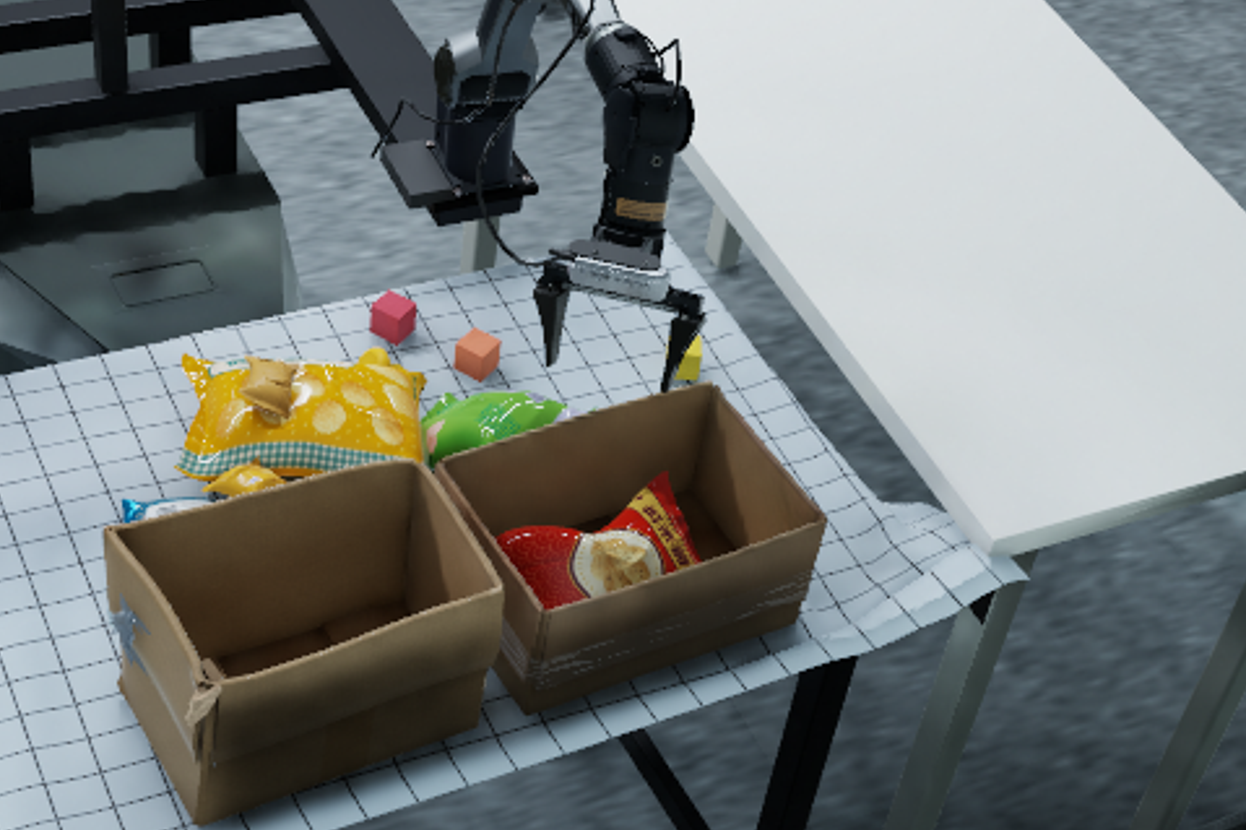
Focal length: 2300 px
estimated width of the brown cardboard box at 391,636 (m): 0.36
